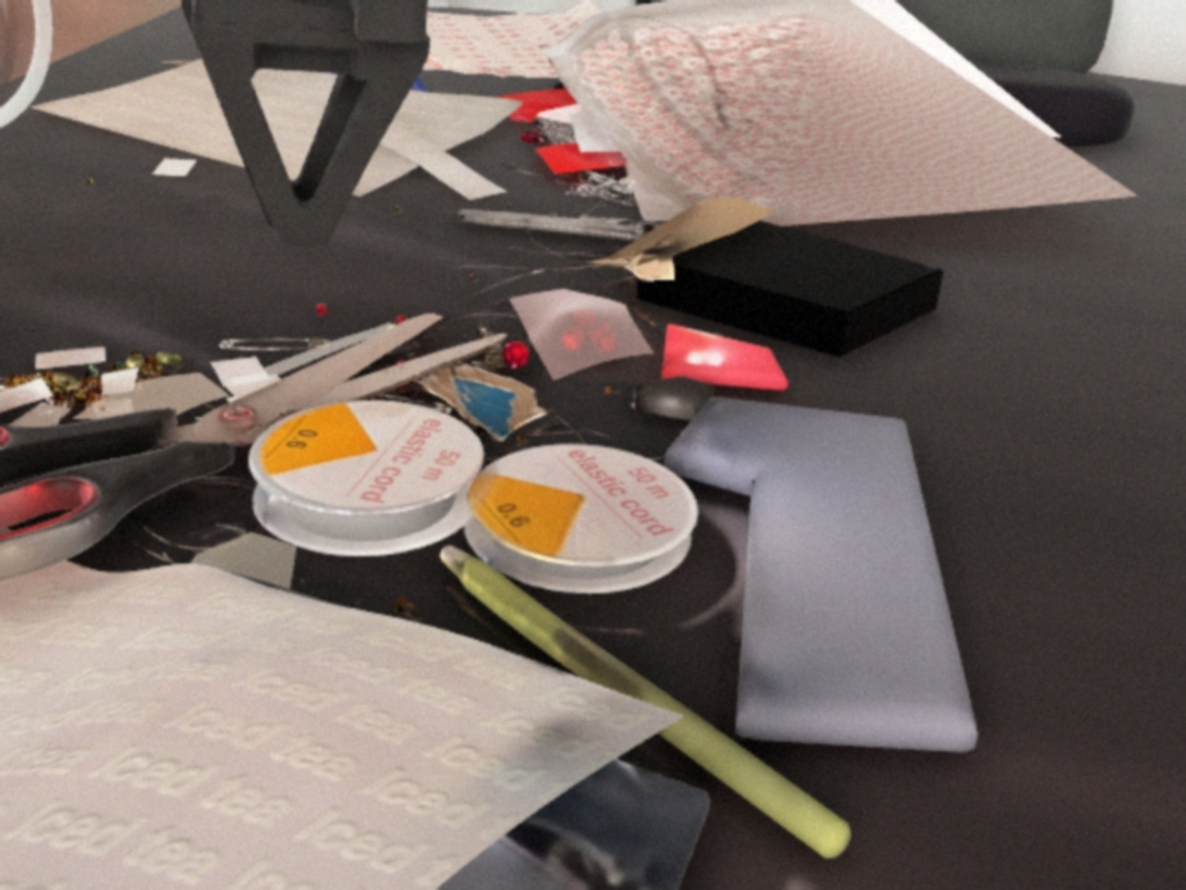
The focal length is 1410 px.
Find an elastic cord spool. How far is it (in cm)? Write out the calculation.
Location: (603, 494)
Edges: (468, 506), (690, 531)
Span in pixels = √((690 − 468)² + (531 − 506)²) = 223 px
True span ≈ 6.0 cm
Depth = focal length × true span / span in pixels = 1410 × 6.0 / 223 = 37.9 cm
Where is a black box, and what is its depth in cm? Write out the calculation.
Location: (799, 284)
Edges: (641, 235), (922, 316)
Span in pixels = √((922 − 641)² + (316 − 235)²) = 292 px
True span ≈ 11.2 cm
Depth = focal length × true span / span in pixels = 1410 × 11.2 / 292 = 54.1 cm
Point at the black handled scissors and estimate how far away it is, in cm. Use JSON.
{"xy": [99, 481], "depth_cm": 36.3}
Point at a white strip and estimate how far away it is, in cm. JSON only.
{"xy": [460, 184], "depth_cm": 63.4}
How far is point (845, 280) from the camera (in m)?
0.523
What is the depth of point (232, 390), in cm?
44.5
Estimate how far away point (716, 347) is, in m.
0.492
